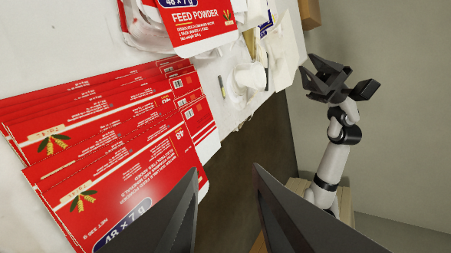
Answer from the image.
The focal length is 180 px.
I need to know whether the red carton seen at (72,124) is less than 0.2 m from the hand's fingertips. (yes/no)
no
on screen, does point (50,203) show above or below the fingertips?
below
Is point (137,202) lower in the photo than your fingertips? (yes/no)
yes
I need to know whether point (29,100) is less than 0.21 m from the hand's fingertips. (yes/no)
no
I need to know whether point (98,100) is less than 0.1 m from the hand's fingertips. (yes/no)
no
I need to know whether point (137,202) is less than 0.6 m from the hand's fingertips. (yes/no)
yes
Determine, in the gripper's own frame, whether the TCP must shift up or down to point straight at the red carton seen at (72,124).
down
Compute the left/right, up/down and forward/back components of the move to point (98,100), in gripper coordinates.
left by 0.185 m; down by 0.011 m; forward by 0.167 m
